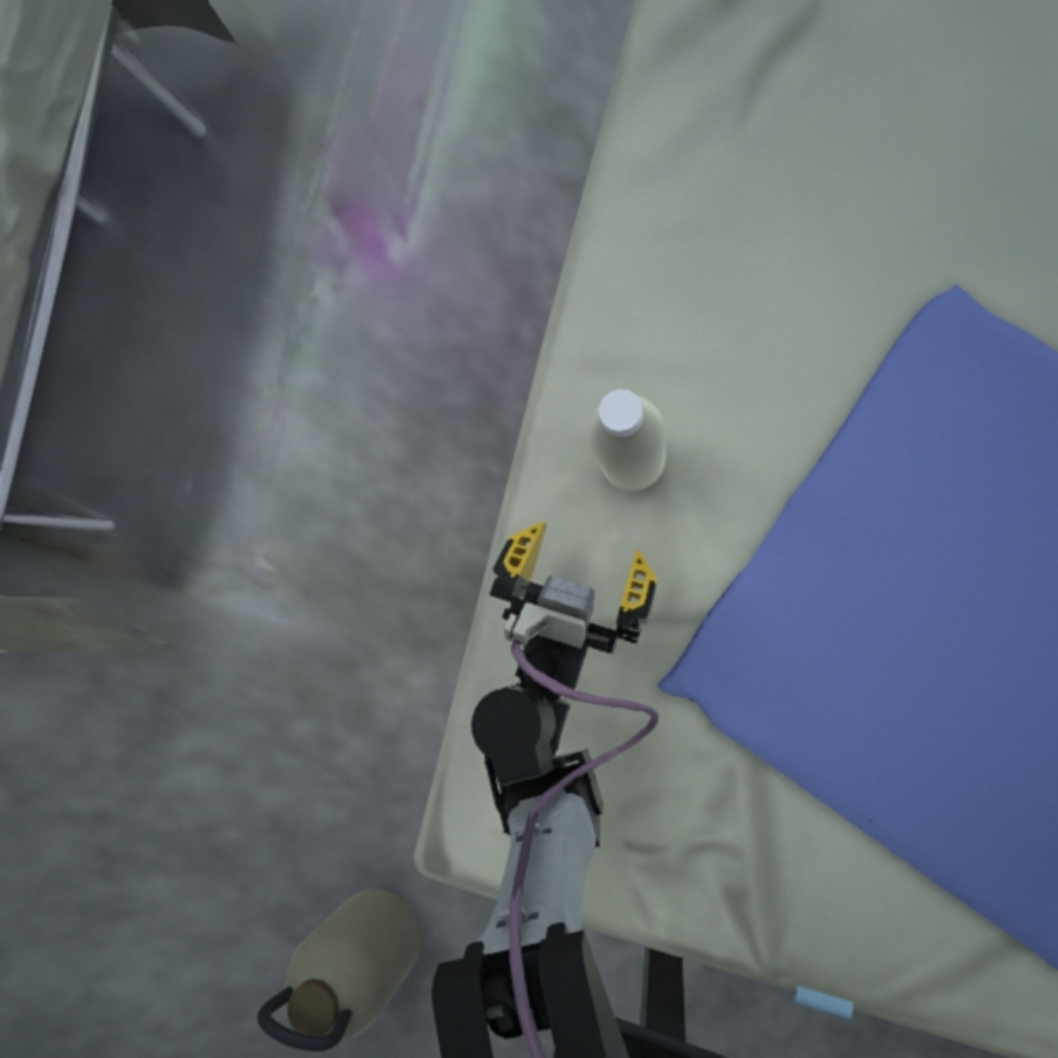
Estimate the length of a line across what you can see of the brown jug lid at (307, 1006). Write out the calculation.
Actual size ≈ 7.5 cm
Edges: (287, 1006), (338, 1006)
Size in pixels = 338 - 287 = 51 px
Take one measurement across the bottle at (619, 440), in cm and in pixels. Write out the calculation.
Actual size ≈ 6.6 cm
Edges: (588, 440), (664, 440)
Size in pixels = 664 - 588 = 76 px
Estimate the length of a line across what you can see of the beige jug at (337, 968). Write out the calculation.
Actual size ≈ 15.7 cm
Edges: (301, 943), (386, 1003)
Size in pixels = √((386 - 301)² + (1003 - 943)²) = 104 px
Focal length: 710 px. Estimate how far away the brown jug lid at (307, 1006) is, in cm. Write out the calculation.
Depth = focal length · actual size / size in pixels = 710 · 7.5 / 51 = 104.4 cm
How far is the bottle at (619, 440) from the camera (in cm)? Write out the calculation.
Depth = focal length · actual size / size in pixels = 710 · 6.6 / 76 = 61.7 cm
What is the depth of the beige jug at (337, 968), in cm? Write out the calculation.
Depth = focal length · actual size / size in pixels = 710 · 15.7 / 104 = 107.2 cm
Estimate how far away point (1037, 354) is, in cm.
69.0
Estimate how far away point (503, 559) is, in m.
0.659
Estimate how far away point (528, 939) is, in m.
0.420
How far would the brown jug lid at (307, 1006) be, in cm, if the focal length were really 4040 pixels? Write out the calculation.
Depth = focal length · actual size / size in pixels = 4040 · 7.5 / 51 = 594.1 cm
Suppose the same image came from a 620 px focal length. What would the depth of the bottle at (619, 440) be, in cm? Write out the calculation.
Depth = focal length · actual size / size in pixels = 620 · 6.6 / 76 = 53.8 cm
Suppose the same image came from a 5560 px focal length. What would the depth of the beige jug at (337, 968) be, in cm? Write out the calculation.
Depth = focal length · actual size / size in pixels = 5560 · 15.7 / 104 = 839.3 cm
